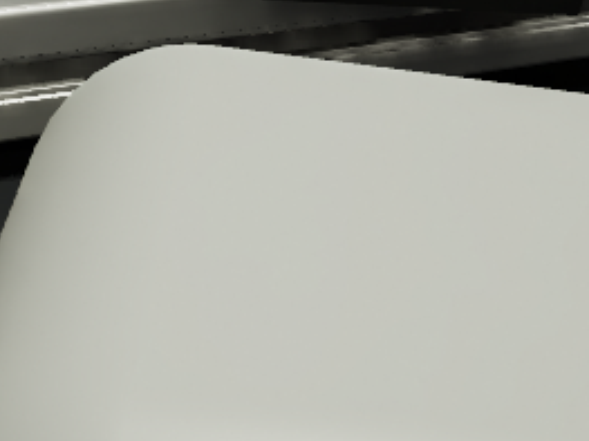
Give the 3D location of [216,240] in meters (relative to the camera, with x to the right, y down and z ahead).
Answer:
(-0.009, 0.002, 0.124)

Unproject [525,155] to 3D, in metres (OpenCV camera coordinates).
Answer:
(0.031, -0.009, 0.143)

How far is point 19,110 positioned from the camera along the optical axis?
254 millimetres

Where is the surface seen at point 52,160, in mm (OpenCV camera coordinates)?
(-33, -8, 141)

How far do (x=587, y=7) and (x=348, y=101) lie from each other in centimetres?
19.7

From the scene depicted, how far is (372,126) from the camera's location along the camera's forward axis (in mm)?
143

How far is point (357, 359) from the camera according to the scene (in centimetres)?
11.4

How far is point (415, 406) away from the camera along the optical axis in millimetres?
111

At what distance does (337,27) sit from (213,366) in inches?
7.61

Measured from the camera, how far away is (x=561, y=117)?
0.150 metres

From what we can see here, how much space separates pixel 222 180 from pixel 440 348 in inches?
1.35

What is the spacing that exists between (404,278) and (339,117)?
30 millimetres

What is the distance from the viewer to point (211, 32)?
26.0 centimetres

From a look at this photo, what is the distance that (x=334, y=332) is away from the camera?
0.116 metres

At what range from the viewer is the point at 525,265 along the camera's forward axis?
12.8cm

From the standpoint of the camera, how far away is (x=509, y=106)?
151 mm
